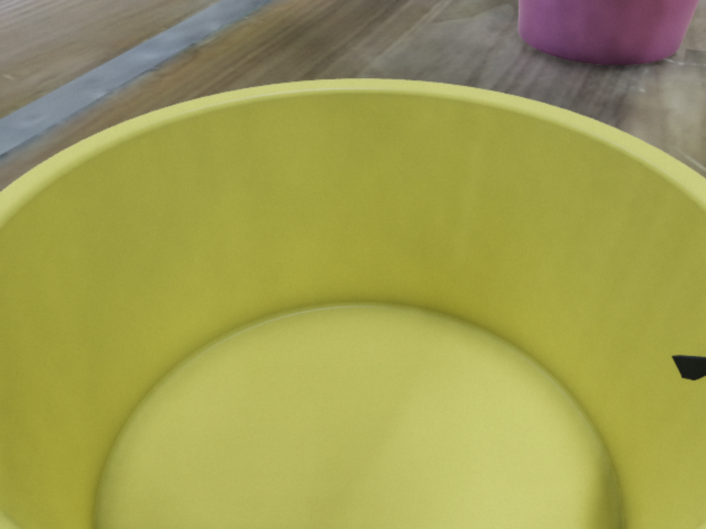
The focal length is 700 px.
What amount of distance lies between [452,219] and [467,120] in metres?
0.017

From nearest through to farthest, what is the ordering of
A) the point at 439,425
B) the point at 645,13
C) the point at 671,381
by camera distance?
the point at 671,381, the point at 439,425, the point at 645,13

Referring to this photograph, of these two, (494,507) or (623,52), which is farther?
(623,52)

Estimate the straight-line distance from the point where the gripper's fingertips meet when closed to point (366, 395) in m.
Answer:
0.022

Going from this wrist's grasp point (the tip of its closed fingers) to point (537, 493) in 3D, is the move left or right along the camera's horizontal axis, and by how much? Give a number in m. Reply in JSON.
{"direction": "right", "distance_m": 0.026}

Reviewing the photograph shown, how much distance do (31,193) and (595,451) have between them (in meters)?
0.086

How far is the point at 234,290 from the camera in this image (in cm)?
12.0

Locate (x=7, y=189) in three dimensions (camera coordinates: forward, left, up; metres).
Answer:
(0.085, 0.042, 0.009)

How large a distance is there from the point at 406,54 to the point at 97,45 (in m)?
0.113

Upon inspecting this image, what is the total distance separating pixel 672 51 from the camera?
238mm

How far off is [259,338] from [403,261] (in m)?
0.029

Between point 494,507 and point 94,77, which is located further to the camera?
point 94,77

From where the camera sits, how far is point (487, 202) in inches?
4.42

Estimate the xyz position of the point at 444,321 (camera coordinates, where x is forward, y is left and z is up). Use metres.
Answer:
(0.126, -0.016, -0.010)

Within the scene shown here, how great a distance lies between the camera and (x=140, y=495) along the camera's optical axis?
9.8 cm

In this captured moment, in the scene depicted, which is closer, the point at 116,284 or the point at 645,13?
the point at 116,284

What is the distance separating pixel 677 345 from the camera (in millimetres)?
86

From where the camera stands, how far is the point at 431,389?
0.372 ft

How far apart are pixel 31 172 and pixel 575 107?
0.549 ft

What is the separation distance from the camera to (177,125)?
4.00 inches

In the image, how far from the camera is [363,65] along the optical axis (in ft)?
0.782

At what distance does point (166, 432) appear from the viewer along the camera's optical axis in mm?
107

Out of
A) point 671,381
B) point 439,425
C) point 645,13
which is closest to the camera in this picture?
point 671,381

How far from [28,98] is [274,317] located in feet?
0.467

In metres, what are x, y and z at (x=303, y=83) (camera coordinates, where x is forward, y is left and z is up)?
(0.110, 0.008, 0.029)

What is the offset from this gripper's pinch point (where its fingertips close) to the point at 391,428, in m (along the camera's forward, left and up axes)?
(0.017, -0.005, -0.006)
